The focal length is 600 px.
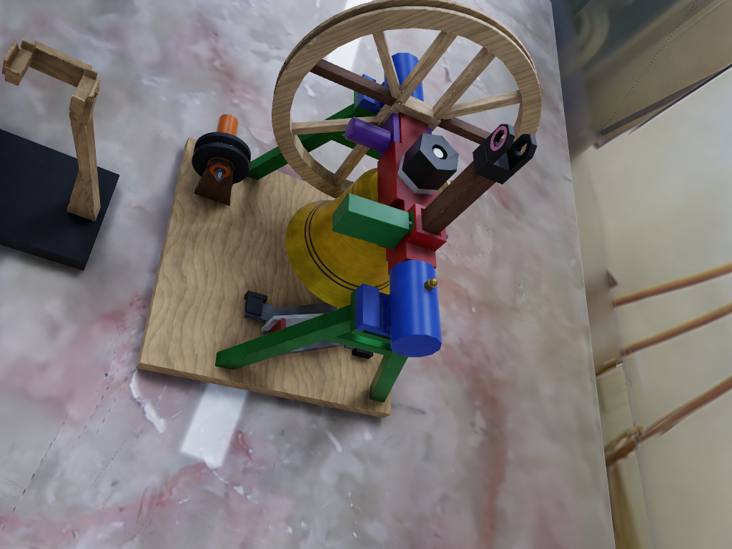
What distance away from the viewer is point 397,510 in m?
0.425

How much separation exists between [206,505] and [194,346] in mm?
98

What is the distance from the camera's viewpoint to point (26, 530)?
1.004 ft

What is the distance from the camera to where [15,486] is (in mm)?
312

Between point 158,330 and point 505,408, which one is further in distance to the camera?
point 505,408

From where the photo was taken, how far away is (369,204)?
0.323 metres

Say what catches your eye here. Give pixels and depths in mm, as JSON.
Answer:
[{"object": "stand", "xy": [68, 188], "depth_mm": 392}, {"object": "pulley", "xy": [202, 149], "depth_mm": 409}, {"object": "stay", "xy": [448, 206], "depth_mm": 309}, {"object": "wheel", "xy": [414, 13], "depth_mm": 323}, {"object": "bearing", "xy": [406, 299], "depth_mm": 312}]

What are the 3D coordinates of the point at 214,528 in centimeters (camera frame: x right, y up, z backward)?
(-9.0, -15.1, -35.5)

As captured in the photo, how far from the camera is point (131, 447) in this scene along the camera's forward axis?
0.351 m

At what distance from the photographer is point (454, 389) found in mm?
508

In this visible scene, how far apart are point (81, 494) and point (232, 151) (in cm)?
23.1

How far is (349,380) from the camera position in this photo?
0.439 m

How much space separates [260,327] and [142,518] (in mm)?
141

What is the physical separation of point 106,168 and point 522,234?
17.18 inches

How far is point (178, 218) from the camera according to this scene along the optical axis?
425 millimetres

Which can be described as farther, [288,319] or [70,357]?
[288,319]

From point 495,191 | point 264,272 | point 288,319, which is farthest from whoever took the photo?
point 495,191

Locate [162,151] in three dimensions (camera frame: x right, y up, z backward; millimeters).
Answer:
(-157, 95, -460)
